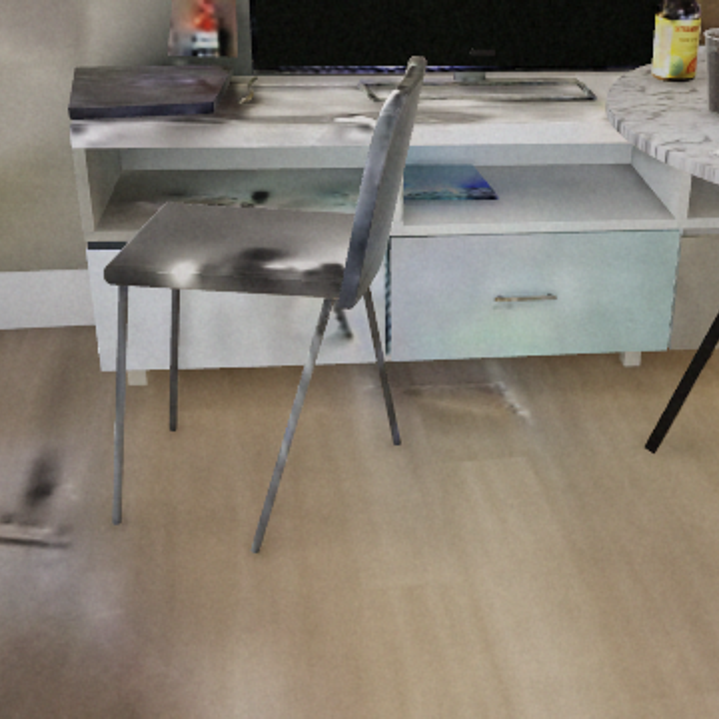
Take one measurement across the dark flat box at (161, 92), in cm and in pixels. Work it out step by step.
True span ≈ 29.7 cm
Edges: (70, 92), (225, 92)
Span in the image = 225 - 70 = 155 px
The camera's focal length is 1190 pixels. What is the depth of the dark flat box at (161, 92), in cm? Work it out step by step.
Distance from the camera = focal length × true span / span in the image = 1190 × 29.7 / 155 = 228.0 cm
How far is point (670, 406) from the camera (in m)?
2.35
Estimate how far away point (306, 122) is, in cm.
227.7
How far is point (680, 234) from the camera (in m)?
2.51
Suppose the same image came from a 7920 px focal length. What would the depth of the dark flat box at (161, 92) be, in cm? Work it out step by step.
Distance from the camera = focal length × true span / span in the image = 7920 × 29.7 / 155 = 1517.6 cm
